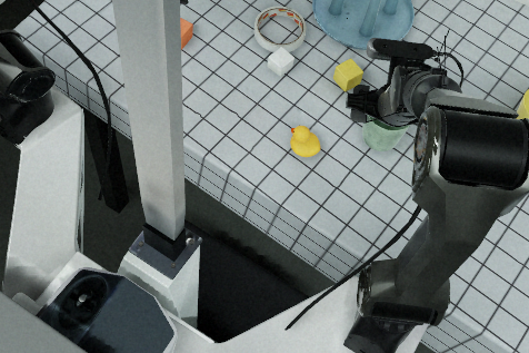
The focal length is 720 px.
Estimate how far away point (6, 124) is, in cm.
101.3
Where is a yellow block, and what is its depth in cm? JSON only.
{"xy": [352, 77], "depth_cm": 116.7}
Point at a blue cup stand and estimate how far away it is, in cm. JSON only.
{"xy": [340, 10], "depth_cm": 126.8}
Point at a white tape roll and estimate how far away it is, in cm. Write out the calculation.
Location: (273, 9)
Edge pixels: (254, 29), (305, 29)
Span in the image = 305 − 254 = 51 px
Real span ≈ 8.8 cm
Distance = focal length × real span / span in the image = 720 × 8.8 / 51 = 124.2 cm
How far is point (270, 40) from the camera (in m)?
1.240
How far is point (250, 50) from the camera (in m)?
1.226
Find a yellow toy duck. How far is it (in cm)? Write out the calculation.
Location: (309, 147)
Edge pixels: (291, 129), (315, 154)
Span in the image = √((315 − 291)² + (154 − 129)²) = 35 px
Real span ≈ 5.3 cm
Distance = focal length × real span / span in the image = 720 × 5.3 / 35 = 109.0 cm
